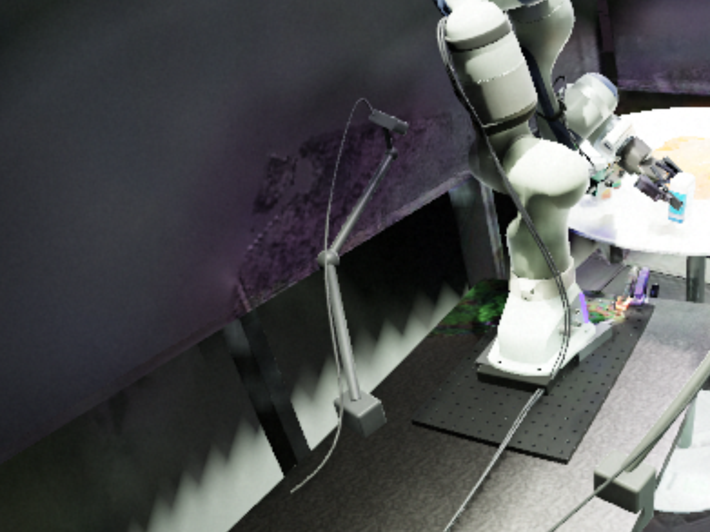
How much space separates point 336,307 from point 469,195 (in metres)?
1.256

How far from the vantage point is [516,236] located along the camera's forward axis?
3.814 ft

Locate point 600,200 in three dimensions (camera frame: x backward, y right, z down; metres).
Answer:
(-1.518, 0.567, -0.149)

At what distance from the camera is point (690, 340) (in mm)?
1181

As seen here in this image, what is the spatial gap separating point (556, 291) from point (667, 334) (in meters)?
0.258

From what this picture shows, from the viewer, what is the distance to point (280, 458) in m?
2.245

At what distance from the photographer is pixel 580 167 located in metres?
1.033

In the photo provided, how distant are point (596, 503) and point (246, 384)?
138.2cm

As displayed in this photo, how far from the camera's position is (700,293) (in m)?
1.747

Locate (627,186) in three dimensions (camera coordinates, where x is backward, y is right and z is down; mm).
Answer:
(-1565, 658, -191)

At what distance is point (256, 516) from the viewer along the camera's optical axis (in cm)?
109.6

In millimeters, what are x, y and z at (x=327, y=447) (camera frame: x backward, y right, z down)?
(-1214, -51, 328)

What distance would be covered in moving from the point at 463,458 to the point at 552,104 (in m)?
0.660

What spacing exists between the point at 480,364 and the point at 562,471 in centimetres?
29.7

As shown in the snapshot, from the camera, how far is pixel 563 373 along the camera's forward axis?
1.197 meters

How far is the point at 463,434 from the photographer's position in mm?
1133

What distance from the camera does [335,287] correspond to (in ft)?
4.617
